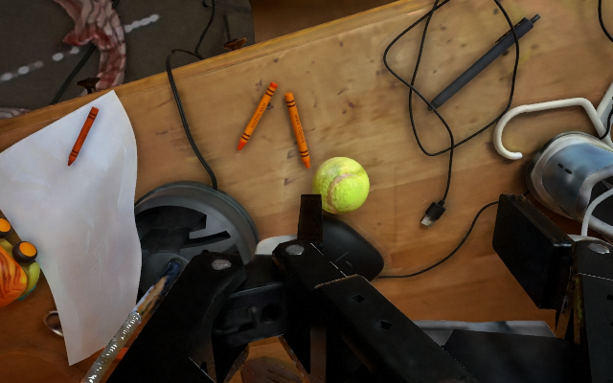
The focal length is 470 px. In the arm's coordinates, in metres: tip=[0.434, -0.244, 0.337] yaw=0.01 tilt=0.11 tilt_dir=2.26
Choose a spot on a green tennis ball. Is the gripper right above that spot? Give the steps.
Green tennis ball: at (346, 180)
Spot straight below the gripper: (363, 99)
Gap right in the picture ≈ -0.019 m
Gap up in the picture ≈ -0.076 m
Picture right, in the arm's axes = (cos(yaw), sin(yaw)) = (cos(0.01), sin(0.01)) = (1.000, 0.010)
Picture up, in the arm's axes = (-sin(yaw), cos(yaw)) = (-0.010, 1.000)
Move = gap right × picture right + gap up × picture up = -0.019 × (1.000, 0.010) + (-0.076) × (-0.010, 1.000) = (-0.018, -0.076) m
New position = tip + move = (0.434, -0.244) + (-0.018, -0.076) = (0.416, -0.320) m
Length of the move = √((-0.018)² + (-0.076)²) = 0.078 m
Lined up (within 0.02 m)? 0.078 ≥ 0.02, so no
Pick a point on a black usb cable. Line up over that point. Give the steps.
Black usb cable: at (436, 211)
Spot straight below the gripper: (363, 99)
Gap right in the picture ≈ 0.086 m
Gap up in the picture ≈ -0.126 m
Picture right, in the arm's axes = (cos(yaw), sin(yaw)) = (cos(0.01), sin(0.01)) = (1.000, 0.010)
Picture up, in the arm's axes = (-sin(yaw), cos(yaw)) = (-0.010, 1.000)
Move = gap right × picture right + gap up × picture up = 0.086 × (1.000, 0.010) + (-0.126) × (-0.010, 1.000) = (0.087, -0.125) m
New position = tip + move = (0.434, -0.244) + (0.087, -0.125) = (0.521, -0.369) m
Length of the move = √(0.087² + (-0.125)²) = 0.152 m
Lined up already (within 0.02 m)? 0.152 ≥ 0.02, so no
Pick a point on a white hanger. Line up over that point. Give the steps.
White hanger: at (600, 120)
Spot straight below the gripper: (363, 99)
Gap right in the picture ≈ 0.249 m
Gap up in the picture ≈ -0.021 m
Picture right, in the arm's axes = (cos(yaw), sin(yaw)) = (cos(0.01), sin(0.01)) = (1.000, 0.010)
Picture up, in the arm's axes = (-sin(yaw), cos(yaw)) = (-0.010, 1.000)
Move = gap right × picture right + gap up × picture up = 0.249 × (1.000, 0.010) + (-0.021) × (-0.010, 1.000) = (0.249, -0.019) m
New position = tip + move = (0.434, -0.244) + (0.249, -0.019) = (0.683, -0.263) m
Length of the move = √(0.249² + (-0.019)²) = 0.250 m
Lined up already (within 0.02 m)? 0.250 ≥ 0.02, so no
